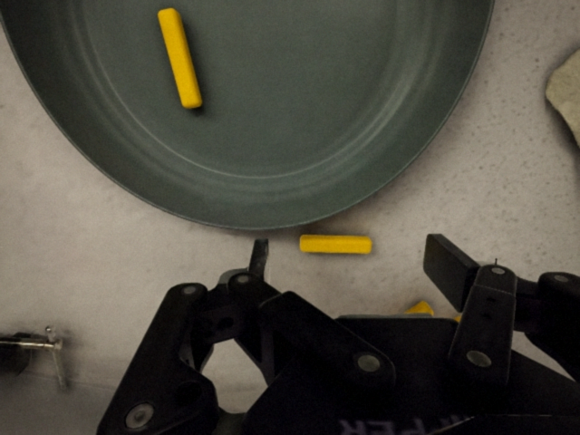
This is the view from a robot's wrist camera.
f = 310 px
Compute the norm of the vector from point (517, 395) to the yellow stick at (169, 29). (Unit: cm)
~21.5 cm

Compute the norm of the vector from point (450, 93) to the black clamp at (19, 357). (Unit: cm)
~36.4 cm

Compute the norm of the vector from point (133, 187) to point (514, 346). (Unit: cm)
~33.1 cm

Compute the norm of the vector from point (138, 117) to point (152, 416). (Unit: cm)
~18.8 cm

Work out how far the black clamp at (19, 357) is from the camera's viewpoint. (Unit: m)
~0.250 m

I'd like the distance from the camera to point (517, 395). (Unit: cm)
~6.9 cm

